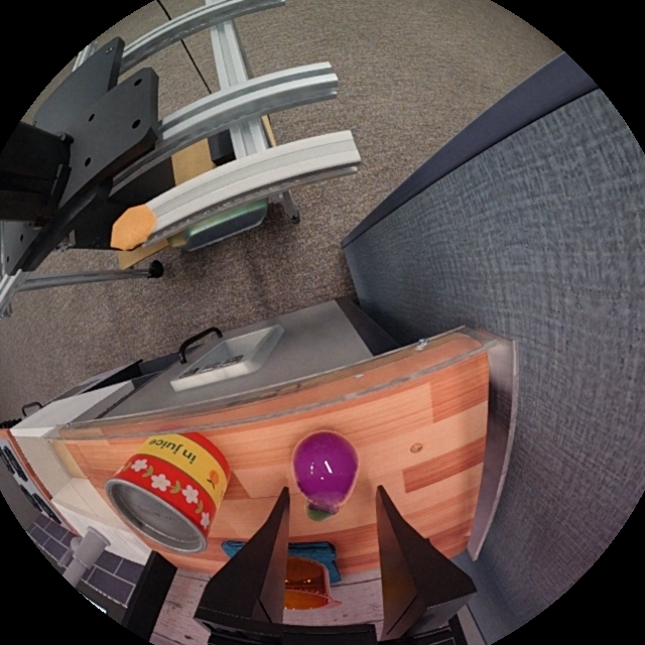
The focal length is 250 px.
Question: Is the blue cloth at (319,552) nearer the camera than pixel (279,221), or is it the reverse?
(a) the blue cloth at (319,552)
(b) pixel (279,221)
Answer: (a) the blue cloth at (319,552)

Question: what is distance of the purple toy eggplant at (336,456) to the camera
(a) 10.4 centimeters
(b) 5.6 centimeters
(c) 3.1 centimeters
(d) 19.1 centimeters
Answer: (a) 10.4 centimeters

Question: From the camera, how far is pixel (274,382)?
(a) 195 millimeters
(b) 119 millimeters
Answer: (a) 195 millimeters

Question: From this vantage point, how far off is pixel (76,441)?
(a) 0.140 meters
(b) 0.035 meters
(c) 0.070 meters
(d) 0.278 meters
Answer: (a) 0.140 meters

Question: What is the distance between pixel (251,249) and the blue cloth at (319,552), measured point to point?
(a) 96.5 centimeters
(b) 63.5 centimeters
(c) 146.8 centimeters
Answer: (b) 63.5 centimeters

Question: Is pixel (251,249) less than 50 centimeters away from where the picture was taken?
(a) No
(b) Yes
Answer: (a) No

